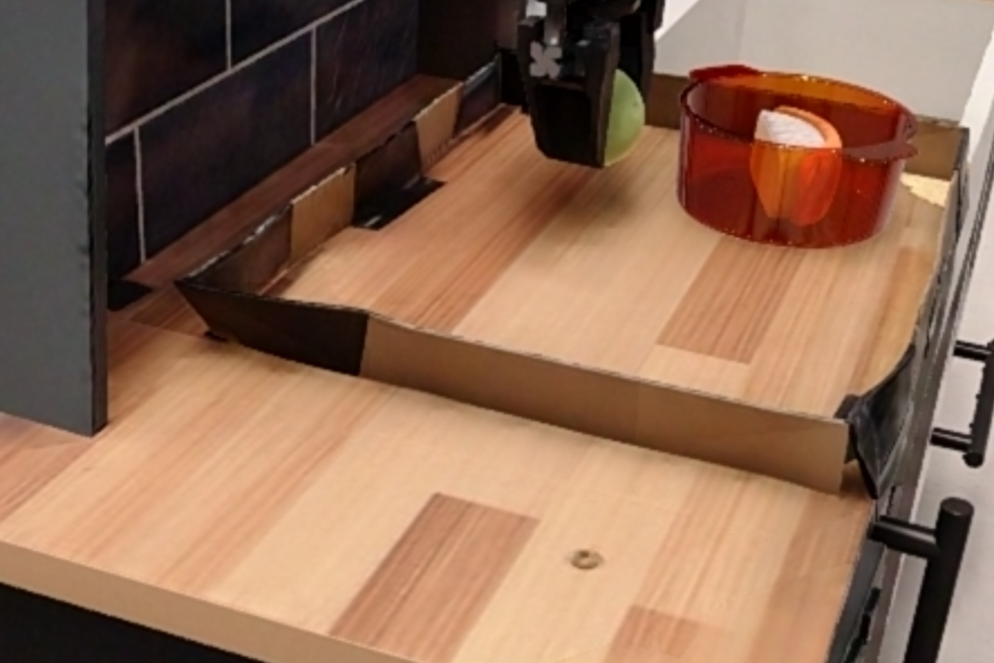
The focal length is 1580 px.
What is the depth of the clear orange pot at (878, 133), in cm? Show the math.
Physical size ≈ 7.8 cm
Edge pixels: (678, 144), (899, 176)
Apparent size = √((899 − 678)² + (176 − 144)²) = 223 px
Distance = focal length × physical size / apparent size = 1580 × 7.8 / 223 = 55.3 cm
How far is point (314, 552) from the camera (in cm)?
38.0
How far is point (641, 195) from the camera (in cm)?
59.2
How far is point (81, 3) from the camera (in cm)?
37.1
